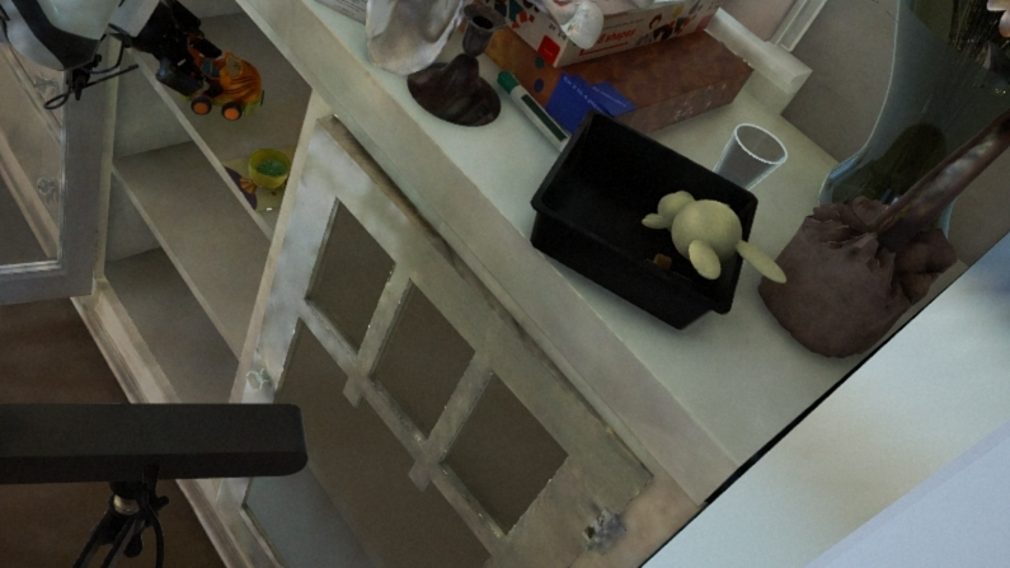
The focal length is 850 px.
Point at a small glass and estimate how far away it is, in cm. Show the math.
Location: (734, 164)
Edge pixels: (726, 144), (774, 170)
Size in pixels = √((774 − 726)² + (170 − 144)²) = 55 px
True size ≈ 5.0 cm
Distance = focal length × true size ÷ size in pixels = 850 × 5.0 ÷ 55 = 77.3 cm
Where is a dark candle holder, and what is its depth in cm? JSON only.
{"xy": [432, 92], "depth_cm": 79.6}
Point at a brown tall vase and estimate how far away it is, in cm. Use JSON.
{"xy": [882, 267], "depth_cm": 66.1}
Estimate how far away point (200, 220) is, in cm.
150.2
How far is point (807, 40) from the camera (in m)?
0.956
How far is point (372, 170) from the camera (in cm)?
87.3
